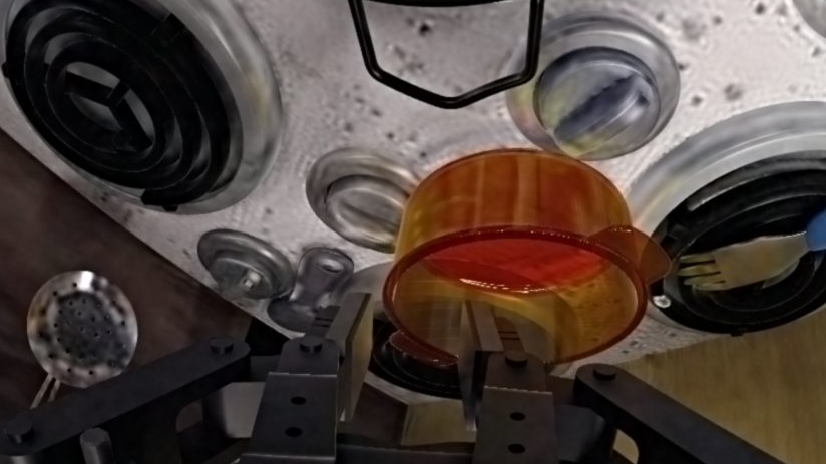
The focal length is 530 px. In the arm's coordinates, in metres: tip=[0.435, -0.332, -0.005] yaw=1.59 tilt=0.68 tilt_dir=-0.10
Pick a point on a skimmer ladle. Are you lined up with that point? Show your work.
Skimmer ladle: pixel (66, 331)
Where the gripper would land if lowered straight down: (441, 199)
Gap right in the image ≈ -0.138 m
Gap up in the image ≈ -0.036 m
Image right, in the arm's axes = (cos(yaw), sin(yaw)) = (cos(1.59), sin(1.59)) = (-0.019, 1.000)
Image up, in the arm's axes = (-sin(yaw), cos(yaw)) = (-1.000, -0.019)
Move = gap right * image right + gap up * image up = -0.138 * (-0.019, 1.000) + (-0.036) * (-1.000, -0.019) = (0.039, -0.137) m
Goal = tip + move = (0.435, -0.332) + (0.039, -0.137) = (0.474, -0.469) m
Distance to move = sqrt(0.039^2 + (-0.137)^2) = 0.142 m
Lined up (within 0.02 m)? 0.142 >= 0.02, so no
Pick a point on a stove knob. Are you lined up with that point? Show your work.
Stove knob: pixel (592, 101)
Where the gripper would land if lowered straight down: (441, 199)
Gap right in the image ≈ 0.040 m
Gap up in the image ≈ 0.048 m
Image right, in the arm's axes = (cos(yaw), sin(yaw)) = (cos(1.59), sin(1.59)) = (-0.019, 1.000)
Image up, in the arm's axes = (-sin(yaw), cos(yaw)) = (-1.000, -0.019)
Move = gap right * image right + gap up * image up = 0.040 * (-0.019, 1.000) + 0.048 * (-1.000, -0.019) = (-0.049, 0.039) m
Goal = tip + move = (0.435, -0.332) + (-0.049, 0.039) = (0.386, -0.293) m
Distance to move = sqrt((-0.049)^2 + 0.039^2) = 0.063 m
Lined up (within 0.02 m)? 0.063 >= 0.02, so no
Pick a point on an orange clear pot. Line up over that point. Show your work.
Orange clear pot: pixel (580, 298)
Where the gripper would land if lowered straight down: (441, 199)
Gap right in the image ≈ 0.059 m
Gap up in the image ≈ -0.037 m
Image right, in the arm's axes = (cos(yaw), sin(yaw)) = (cos(1.59), sin(1.59)) = (-0.019, 1.000)
Image up, in the arm's axes = (-sin(yaw), cos(yaw)) = (-1.000, -0.019)
Move = gap right * image right + gap up * image up = 0.059 * (-0.019, 1.000) + (-0.037) * (-1.000, -0.019) = (0.036, 0.060) m
Goal = tip + move = (0.435, -0.332) + (0.036, 0.060) = (0.471, -0.272) m
Distance to move = sqrt(0.036^2 + 0.060^2) = 0.070 m
Already lined up (within 0.02 m)? 0.070 >= 0.02, so no
